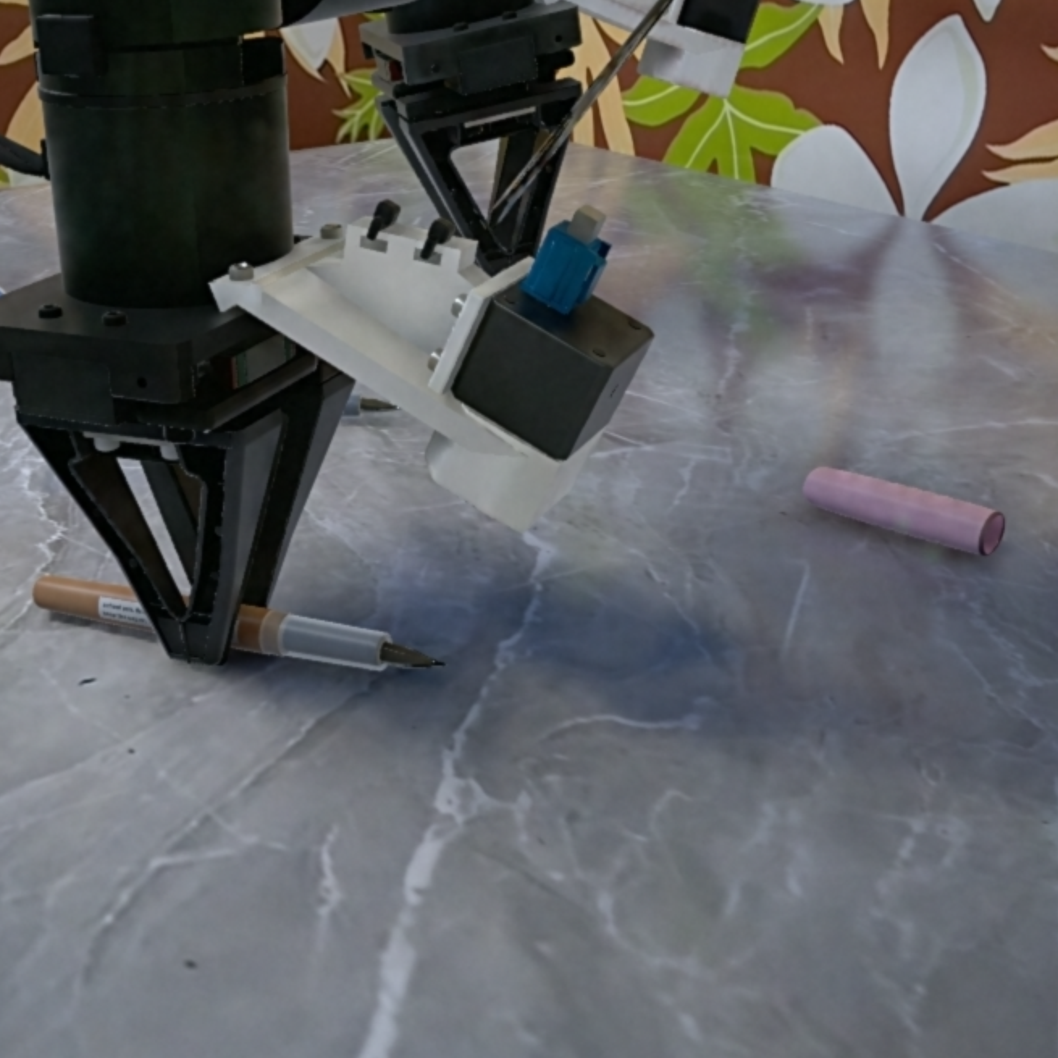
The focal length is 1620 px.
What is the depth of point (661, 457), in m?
0.556
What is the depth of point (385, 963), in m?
0.313
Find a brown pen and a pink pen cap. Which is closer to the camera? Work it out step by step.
Brown pen: at (377, 653), depth ~ 41.1 cm
Pink pen cap: at (942, 516), depth ~ 46.9 cm
Comparison: 41.1 < 46.9
Closer: brown pen
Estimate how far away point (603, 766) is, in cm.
37.5
